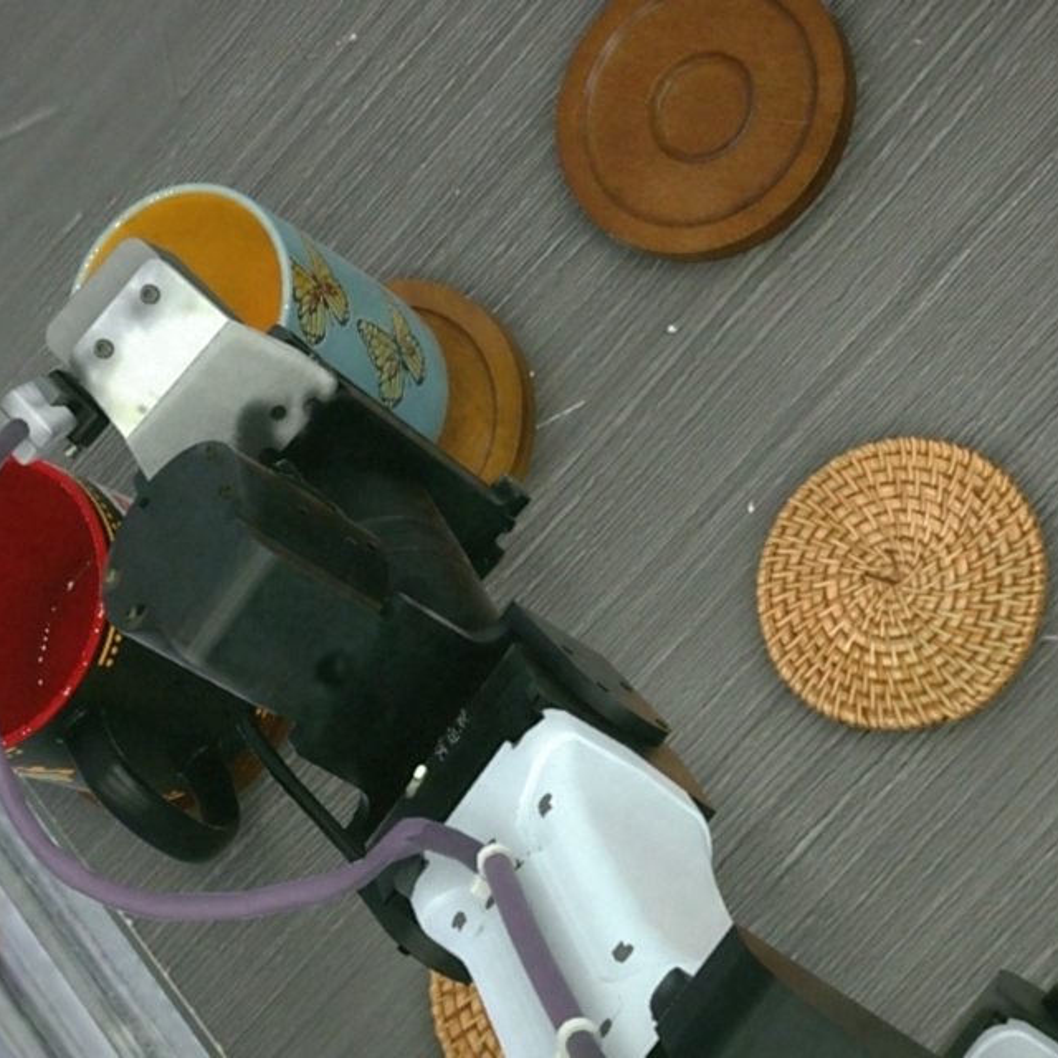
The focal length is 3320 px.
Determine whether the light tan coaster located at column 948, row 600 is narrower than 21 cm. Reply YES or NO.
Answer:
YES
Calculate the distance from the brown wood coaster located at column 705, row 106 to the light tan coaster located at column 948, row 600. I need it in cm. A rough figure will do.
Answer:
approximately 20 cm
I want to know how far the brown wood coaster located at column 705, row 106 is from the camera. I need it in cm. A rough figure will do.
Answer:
approximately 116 cm
